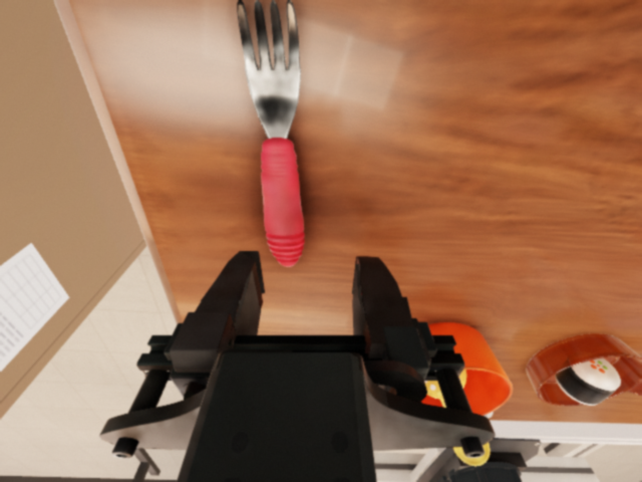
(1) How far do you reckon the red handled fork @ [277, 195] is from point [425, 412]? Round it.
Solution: About 11 centimetres.
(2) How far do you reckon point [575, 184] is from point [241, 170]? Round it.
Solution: About 19 centimetres.
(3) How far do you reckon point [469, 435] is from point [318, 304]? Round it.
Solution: About 15 centimetres.
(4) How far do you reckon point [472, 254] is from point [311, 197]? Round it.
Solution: About 11 centimetres.
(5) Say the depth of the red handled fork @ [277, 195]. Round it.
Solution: About 14 centimetres.
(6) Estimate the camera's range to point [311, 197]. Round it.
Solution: About 16 centimetres.
